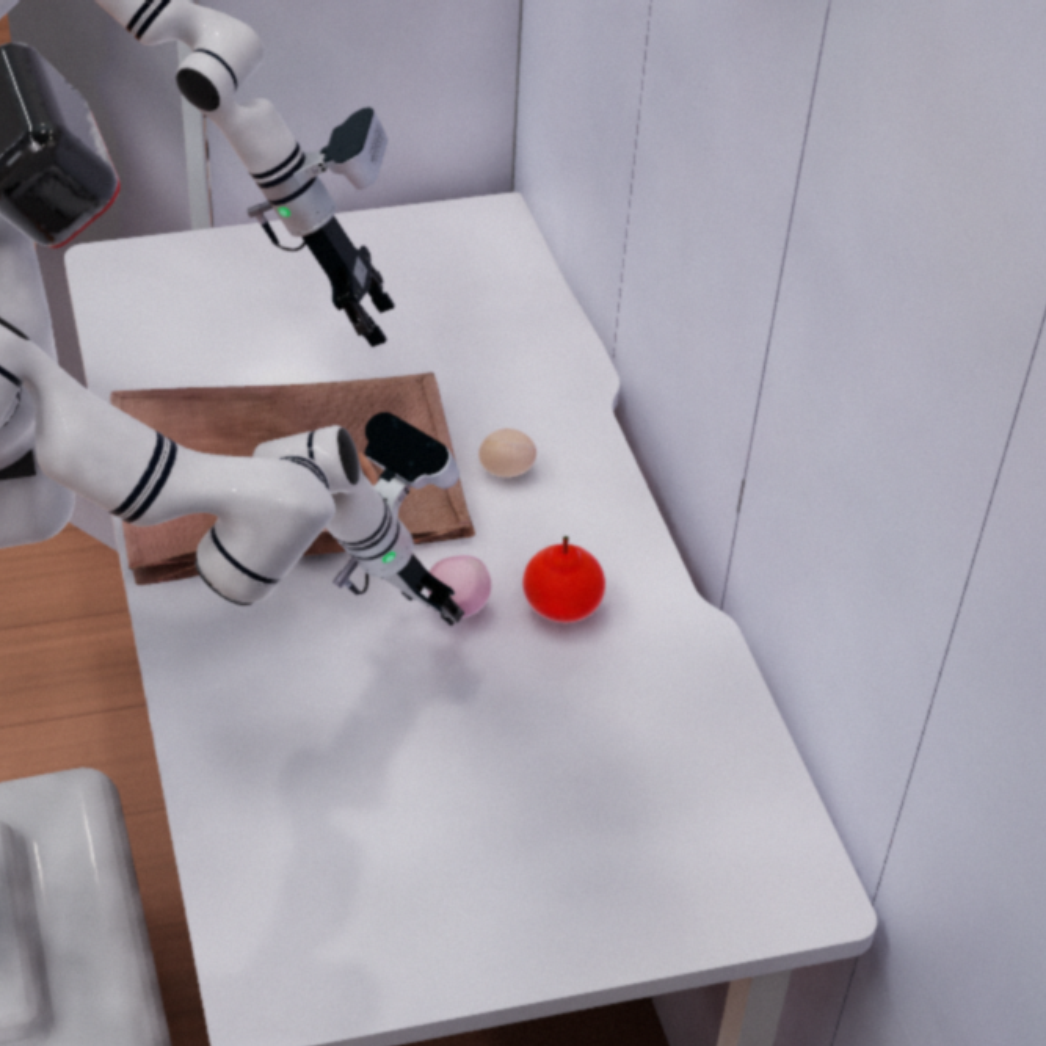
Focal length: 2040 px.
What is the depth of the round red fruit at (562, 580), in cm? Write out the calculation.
Real size ≈ 8.3 cm
Endpoints: (541, 549), (586, 616)
Size in pixels = sqrt((586 - 541)^2 + (616 - 549)^2) = 81 px
Distance = focal length * real size / size in pixels = 2040 * 8.3 / 81 = 209.0 cm
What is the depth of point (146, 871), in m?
2.77
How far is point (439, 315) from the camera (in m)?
2.45
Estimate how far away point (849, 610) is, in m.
1.80
